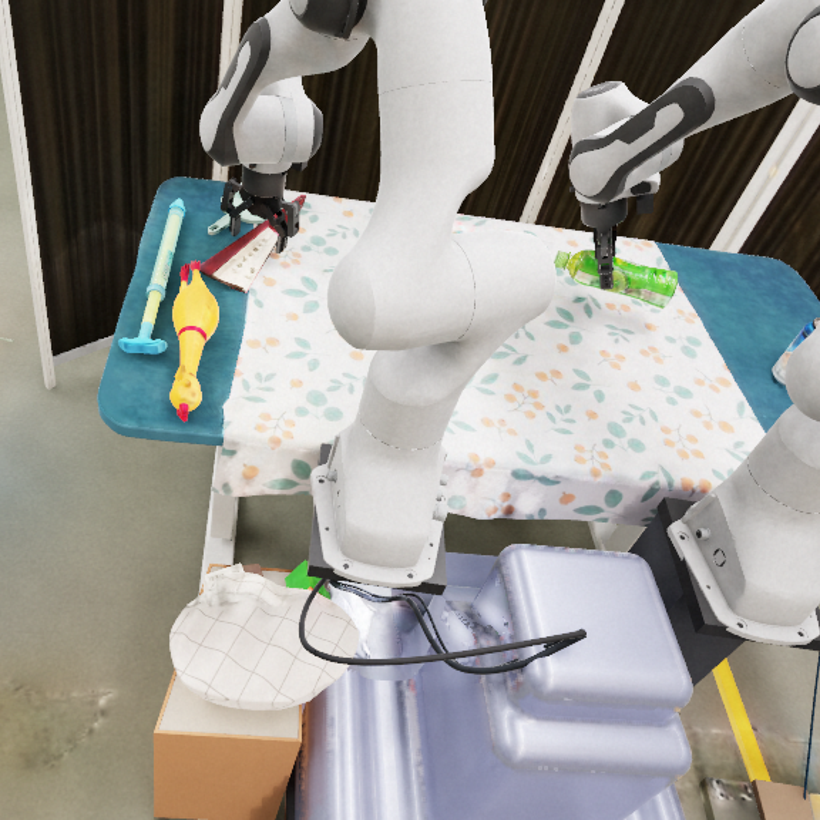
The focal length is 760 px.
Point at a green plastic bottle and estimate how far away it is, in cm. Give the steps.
Location: (628, 284)
Edges: (613, 276), (674, 291)
Apparent span = √((674 − 613)² + (291 − 276)²) = 63 px
True span ≈ 10.6 cm
Distance = focal length × true span / apparent span = 760 × 10.6 / 63 = 127.9 cm
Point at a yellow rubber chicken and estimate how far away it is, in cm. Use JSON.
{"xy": [188, 305], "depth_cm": 116.2}
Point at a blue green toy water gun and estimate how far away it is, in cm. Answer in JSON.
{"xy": [158, 345], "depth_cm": 114.7}
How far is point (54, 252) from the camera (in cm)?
182.0
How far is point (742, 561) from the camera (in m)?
0.945
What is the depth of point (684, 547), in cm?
102.4
